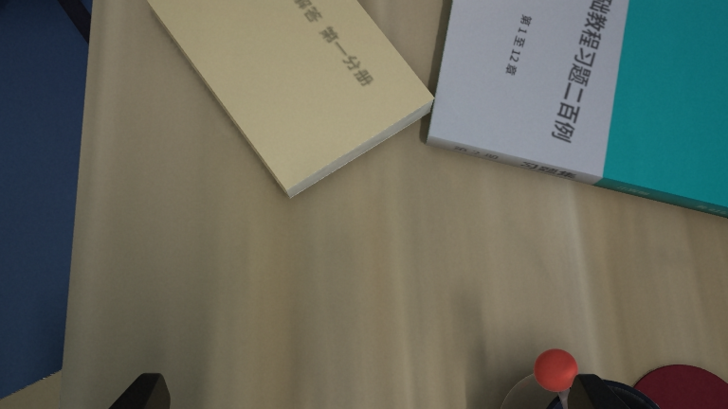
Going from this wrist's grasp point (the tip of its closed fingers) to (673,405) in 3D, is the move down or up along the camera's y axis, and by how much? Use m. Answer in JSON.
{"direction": "down", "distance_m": 0.098}

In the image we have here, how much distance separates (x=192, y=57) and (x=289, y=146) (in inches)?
4.12

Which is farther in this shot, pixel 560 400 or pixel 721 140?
pixel 721 140

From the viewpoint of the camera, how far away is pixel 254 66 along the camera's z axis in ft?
1.32

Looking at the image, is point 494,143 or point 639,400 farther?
point 494,143

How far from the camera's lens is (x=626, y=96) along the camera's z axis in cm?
40.2

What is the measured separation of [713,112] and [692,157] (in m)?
0.04

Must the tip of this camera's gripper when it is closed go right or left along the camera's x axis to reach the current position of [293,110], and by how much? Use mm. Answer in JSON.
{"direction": "left", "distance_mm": 53}

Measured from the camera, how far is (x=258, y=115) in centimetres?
39.2

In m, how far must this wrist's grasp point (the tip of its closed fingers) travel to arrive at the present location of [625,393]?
0.25

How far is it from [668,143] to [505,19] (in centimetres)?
15.4

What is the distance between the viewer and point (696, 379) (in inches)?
14.46

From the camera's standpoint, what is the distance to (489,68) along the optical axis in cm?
40.6

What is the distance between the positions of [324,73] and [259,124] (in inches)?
2.47

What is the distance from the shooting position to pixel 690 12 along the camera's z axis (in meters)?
0.42

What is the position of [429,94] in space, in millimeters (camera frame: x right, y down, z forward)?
(49, -82, 396)

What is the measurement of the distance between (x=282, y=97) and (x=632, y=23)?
279mm

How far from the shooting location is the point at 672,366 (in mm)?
369

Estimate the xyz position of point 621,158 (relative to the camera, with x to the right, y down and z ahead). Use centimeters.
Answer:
(18.8, -3.4, 38.9)

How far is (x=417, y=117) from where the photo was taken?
1.357ft

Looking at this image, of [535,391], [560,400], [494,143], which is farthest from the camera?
[494,143]

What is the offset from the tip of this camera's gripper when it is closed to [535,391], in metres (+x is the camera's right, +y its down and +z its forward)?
(0.102, 0.073, 0.206)

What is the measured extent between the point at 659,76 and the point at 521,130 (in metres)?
0.12

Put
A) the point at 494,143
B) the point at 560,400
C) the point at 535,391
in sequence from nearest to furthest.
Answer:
the point at 560,400 → the point at 535,391 → the point at 494,143

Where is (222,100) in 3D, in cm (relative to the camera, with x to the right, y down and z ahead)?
(-10.5, -7.7, 39.5)

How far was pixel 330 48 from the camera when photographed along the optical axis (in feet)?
1.33

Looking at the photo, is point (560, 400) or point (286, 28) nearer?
point (560, 400)
